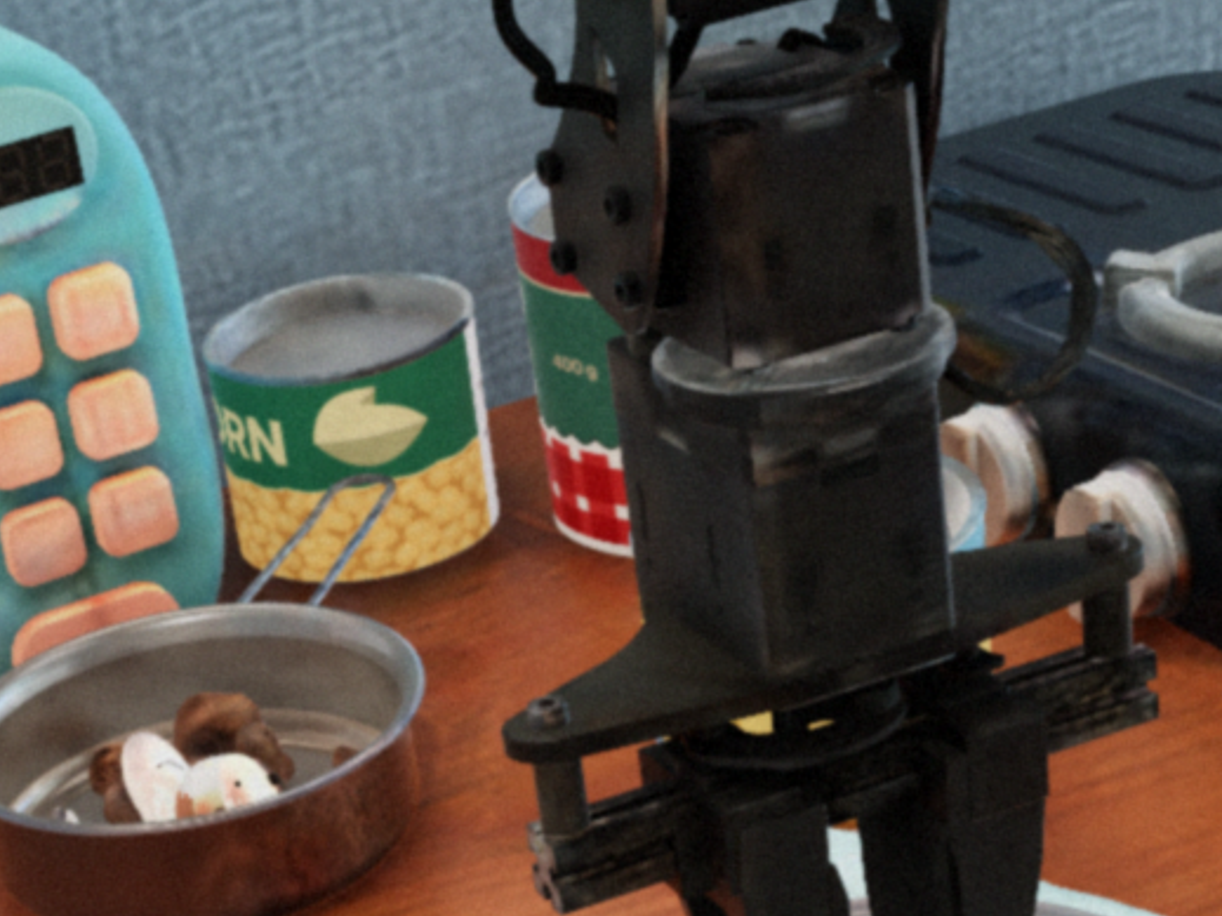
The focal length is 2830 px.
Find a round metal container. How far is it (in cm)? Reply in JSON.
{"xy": [342, 811], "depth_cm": 53.9}
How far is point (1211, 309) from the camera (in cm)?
62.4
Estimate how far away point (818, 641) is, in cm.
39.7
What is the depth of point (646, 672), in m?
0.409
